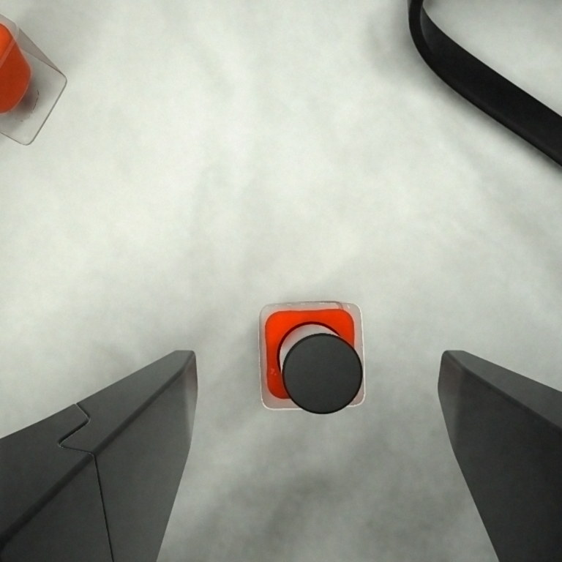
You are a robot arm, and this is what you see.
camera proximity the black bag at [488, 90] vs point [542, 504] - Point [542, 504]
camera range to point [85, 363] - 21.1 cm
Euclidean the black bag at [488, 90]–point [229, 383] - 12.7 cm
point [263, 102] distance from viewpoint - 21.1 cm
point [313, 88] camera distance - 21.5 cm
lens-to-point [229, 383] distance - 21.0 cm
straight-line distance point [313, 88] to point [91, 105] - 7.4 cm
